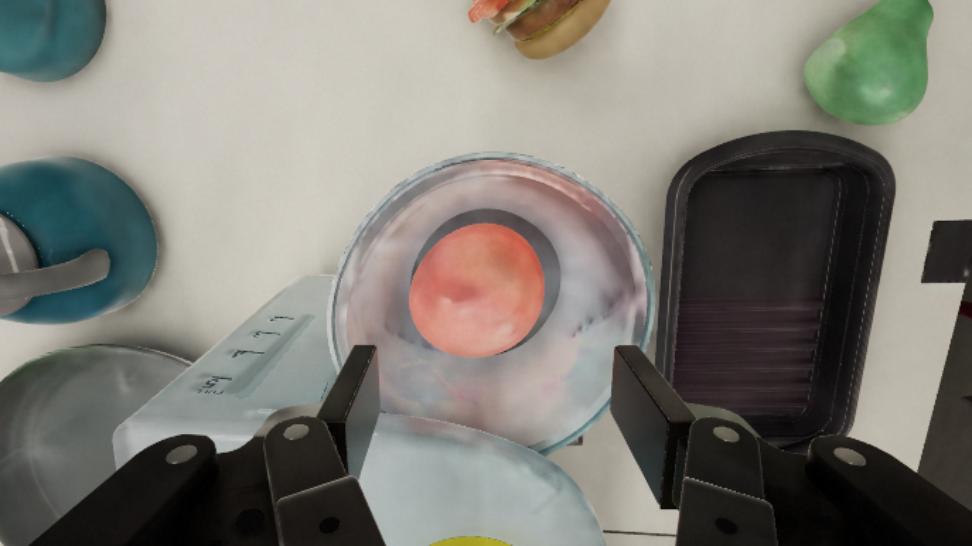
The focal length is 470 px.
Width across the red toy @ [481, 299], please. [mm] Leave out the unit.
54
